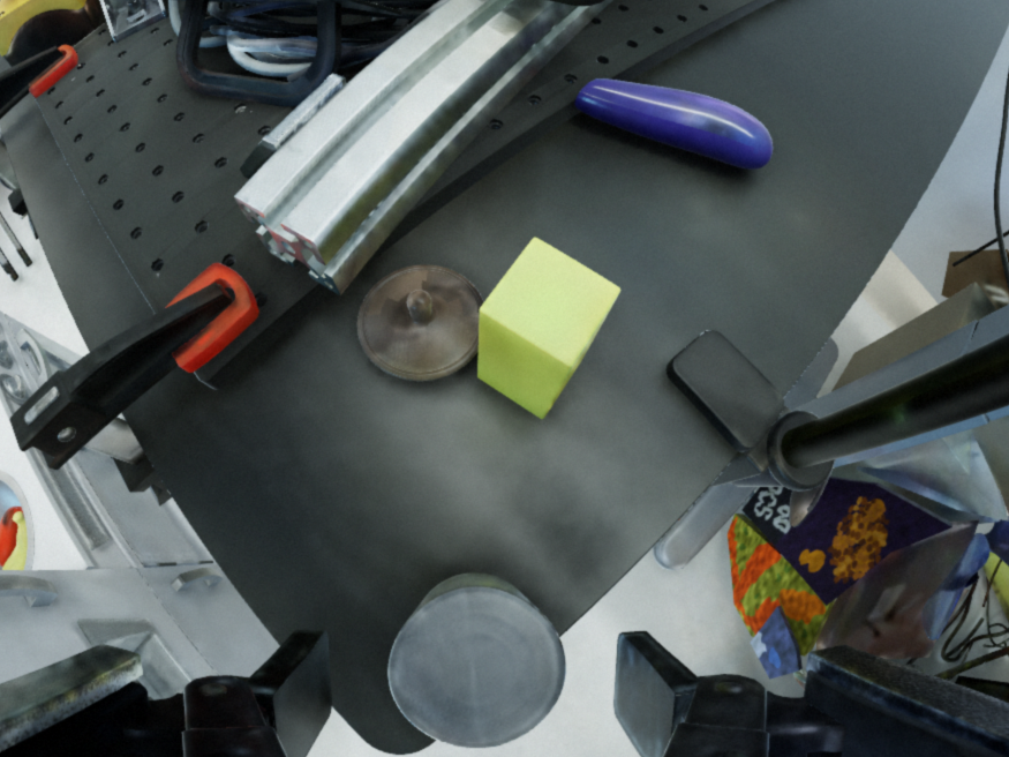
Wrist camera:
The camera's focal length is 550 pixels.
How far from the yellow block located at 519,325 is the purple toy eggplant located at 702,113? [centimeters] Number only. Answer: 15.6
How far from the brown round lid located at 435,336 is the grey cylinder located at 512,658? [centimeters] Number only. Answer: 11.6
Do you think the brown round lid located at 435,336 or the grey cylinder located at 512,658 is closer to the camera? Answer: grey cylinder
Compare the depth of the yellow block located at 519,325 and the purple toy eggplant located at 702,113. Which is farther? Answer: purple toy eggplant
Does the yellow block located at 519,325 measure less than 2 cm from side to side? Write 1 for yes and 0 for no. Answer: 0
